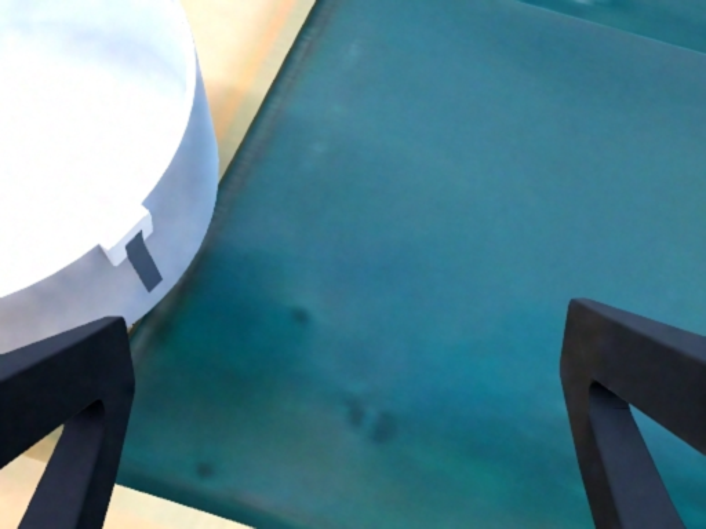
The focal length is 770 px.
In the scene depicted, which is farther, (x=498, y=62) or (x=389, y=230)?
(x=498, y=62)

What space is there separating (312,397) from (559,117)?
0.18 metres

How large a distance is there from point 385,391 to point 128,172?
5.79 inches

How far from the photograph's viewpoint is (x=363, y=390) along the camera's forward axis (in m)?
0.31

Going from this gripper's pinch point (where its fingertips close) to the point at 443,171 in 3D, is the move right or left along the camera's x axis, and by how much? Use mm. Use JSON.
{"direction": "right", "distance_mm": 42}

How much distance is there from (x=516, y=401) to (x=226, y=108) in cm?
18.4

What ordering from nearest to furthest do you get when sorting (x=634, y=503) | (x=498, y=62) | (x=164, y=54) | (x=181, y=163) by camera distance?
(x=634, y=503), (x=181, y=163), (x=164, y=54), (x=498, y=62)

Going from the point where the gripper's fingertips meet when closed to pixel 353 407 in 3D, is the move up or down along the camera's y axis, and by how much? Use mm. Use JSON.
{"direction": "down", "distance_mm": 44}

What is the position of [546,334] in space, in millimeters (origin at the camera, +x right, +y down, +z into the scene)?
(81, 29, 319)

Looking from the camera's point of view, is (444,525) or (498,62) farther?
(498,62)

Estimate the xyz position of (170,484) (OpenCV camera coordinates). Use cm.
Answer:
(-7.0, 8.4, 29.1)

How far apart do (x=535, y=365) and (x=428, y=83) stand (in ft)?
0.48

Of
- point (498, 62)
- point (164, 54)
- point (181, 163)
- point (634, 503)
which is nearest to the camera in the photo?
point (634, 503)

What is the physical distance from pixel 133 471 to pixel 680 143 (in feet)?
0.92

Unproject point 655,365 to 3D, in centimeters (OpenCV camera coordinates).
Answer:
(3.5, 1.2, 8.8)

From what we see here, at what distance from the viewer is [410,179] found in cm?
34.8

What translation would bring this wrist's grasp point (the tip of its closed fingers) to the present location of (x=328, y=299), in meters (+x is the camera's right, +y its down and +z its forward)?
(-0.009, 0.002, 0.200)

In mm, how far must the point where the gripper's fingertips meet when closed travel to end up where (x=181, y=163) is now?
155

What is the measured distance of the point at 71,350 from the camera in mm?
98

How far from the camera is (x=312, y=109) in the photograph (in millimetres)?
363

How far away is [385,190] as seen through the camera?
345 millimetres

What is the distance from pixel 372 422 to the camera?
302 mm

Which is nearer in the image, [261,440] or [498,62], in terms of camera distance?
[261,440]

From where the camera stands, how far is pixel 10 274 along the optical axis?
31.6cm

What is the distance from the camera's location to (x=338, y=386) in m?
0.31

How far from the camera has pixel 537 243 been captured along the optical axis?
1.102ft

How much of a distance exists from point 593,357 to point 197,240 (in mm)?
220
